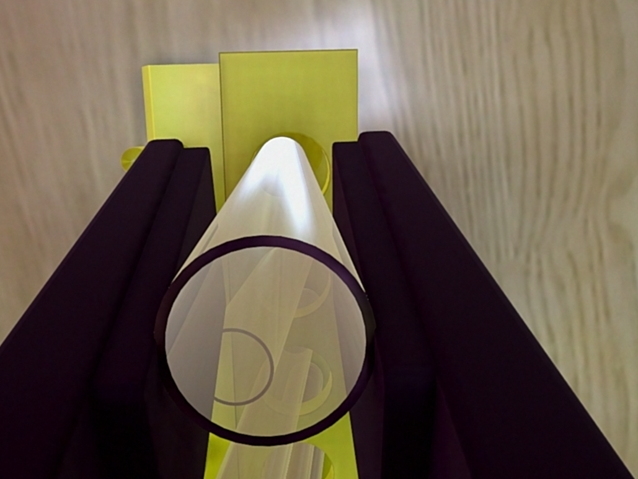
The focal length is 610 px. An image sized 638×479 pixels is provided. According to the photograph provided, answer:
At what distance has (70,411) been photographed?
1.30 inches

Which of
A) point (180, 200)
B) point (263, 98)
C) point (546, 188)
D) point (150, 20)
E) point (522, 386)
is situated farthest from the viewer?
point (546, 188)

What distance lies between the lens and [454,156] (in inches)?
10.41

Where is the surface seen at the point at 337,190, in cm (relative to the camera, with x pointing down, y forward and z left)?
(-0.5, 6.6, -0.2)

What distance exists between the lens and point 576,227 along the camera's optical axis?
27.4 centimetres

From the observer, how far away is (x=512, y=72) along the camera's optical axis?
25.8cm

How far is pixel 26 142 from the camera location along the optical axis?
0.834 ft

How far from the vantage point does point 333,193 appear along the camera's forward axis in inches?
2.81

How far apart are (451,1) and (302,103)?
0.115 meters

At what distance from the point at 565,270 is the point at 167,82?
0.624 feet

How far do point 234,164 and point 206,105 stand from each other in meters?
0.080

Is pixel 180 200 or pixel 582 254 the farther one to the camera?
pixel 582 254

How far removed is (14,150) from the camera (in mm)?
255

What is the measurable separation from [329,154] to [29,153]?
0.148 meters

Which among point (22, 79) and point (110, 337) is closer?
point (110, 337)

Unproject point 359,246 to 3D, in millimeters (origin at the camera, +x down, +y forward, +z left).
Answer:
(1, 49, -3)

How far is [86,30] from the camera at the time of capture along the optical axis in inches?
9.69

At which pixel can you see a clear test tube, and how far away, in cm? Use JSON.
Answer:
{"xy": [271, 291], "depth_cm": 7.4}
